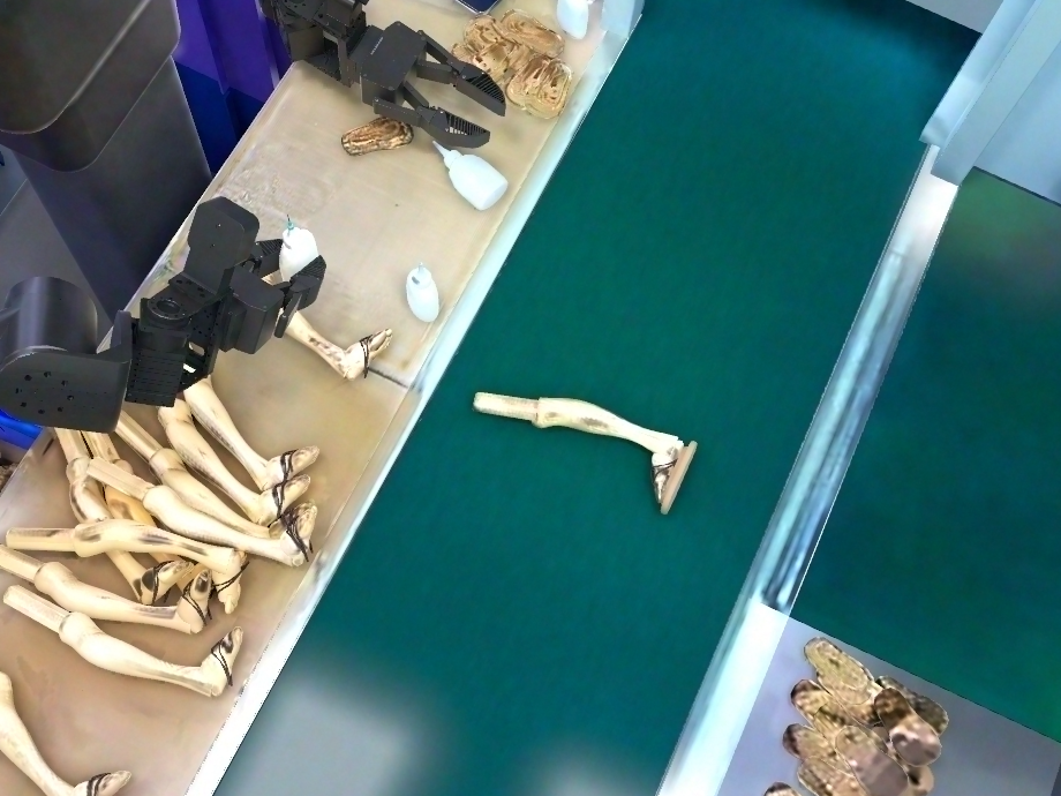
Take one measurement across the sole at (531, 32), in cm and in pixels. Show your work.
True span ≈ 8.4 cm
Edges: (505, 14), (560, 53)
Span in the image = √((560 - 505)² + (53 - 14)²) = 67 px
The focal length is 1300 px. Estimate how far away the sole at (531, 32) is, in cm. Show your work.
Distance = focal length × true span / span in the image = 1300 × 8.4 / 67 = 163.0 cm
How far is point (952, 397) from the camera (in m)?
1.48
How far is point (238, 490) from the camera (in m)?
1.33
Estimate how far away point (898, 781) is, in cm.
127.9
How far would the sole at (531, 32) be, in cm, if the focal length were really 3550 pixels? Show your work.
Distance = focal length × true span / span in the image = 3550 × 8.4 / 67 = 445.1 cm
